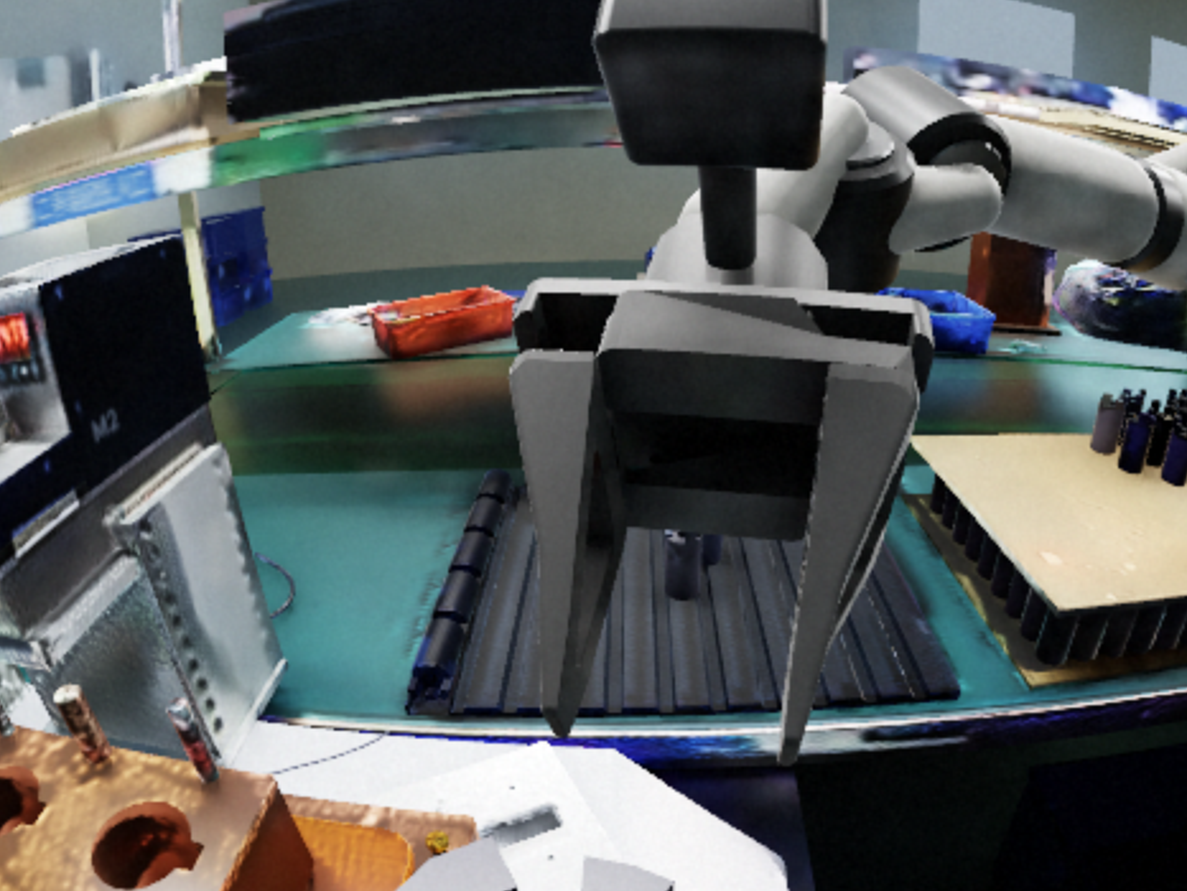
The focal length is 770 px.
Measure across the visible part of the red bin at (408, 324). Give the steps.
Physical span: about 24.2 cm
Edge pixels: (374, 335), (511, 308)
Span in pixels = sqrt((511 - 374)^2 + (335 - 308)^2) = 140 px
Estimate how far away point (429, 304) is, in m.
1.34
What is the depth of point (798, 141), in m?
0.14
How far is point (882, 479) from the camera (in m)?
0.15
